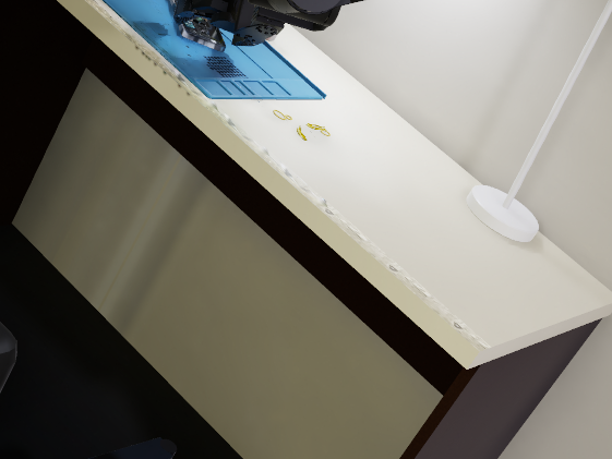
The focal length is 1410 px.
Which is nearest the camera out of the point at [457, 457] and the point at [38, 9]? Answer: The point at [457, 457].
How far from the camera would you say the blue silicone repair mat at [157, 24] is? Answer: Approx. 2.22 m.
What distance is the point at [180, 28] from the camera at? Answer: Approx. 2.24 m.
